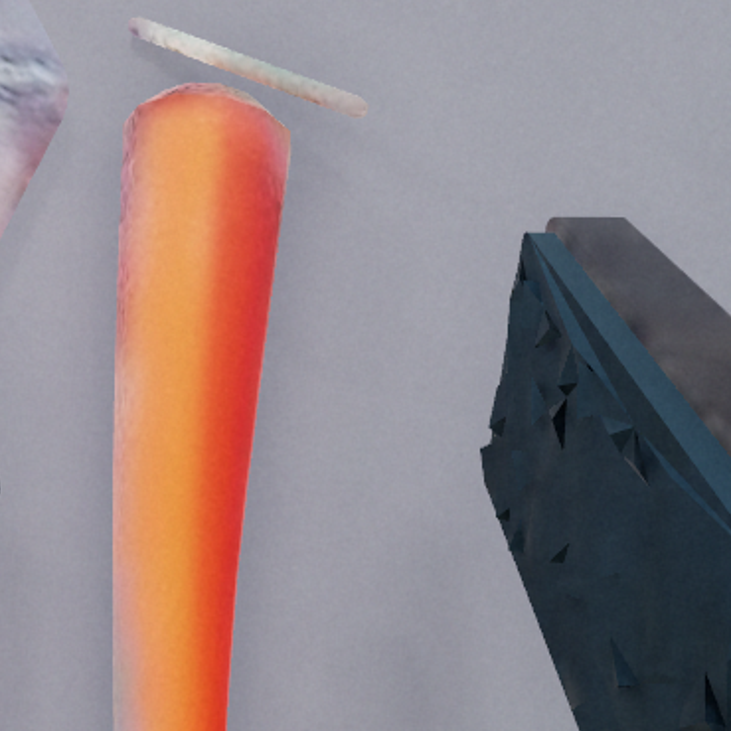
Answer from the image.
Is the spot at (8, 451) more distant from the camera than 5 centimetres? Answer yes or no.
Answer: yes
Length of the straight line joining the spot at (76, 271) and the spot at (568, 554)? Reply in plain English.
Answer: Straight-line distance, the spot at (76, 271) to the spot at (568, 554): 7.8 centimetres.
what depth is the spot at (76, 271) at
Answer in a sentence.
Answer: In camera coordinates, the spot at (76, 271) has a depth of 12.0 centimetres.
is the spot at (494, 605) behind the spot at (568, 554) depth-wise
Answer yes or no.
Answer: yes
Tell me how far into the scene the spot at (415, 607) sits, measured from the camera. Answer in a sentence.
Answer: The spot at (415, 607) appears at a camera distance of 11.5 centimetres.
Range to the spot at (506, 117)? Answer in a sentence.
Answer: The distance from the camera to the spot at (506, 117) comes out to 13.5 centimetres.
what depth is the spot at (251, 718) at
Answer in a sentence.
Answer: The z-distance from the camera to the spot at (251, 718) is 10.9 centimetres.
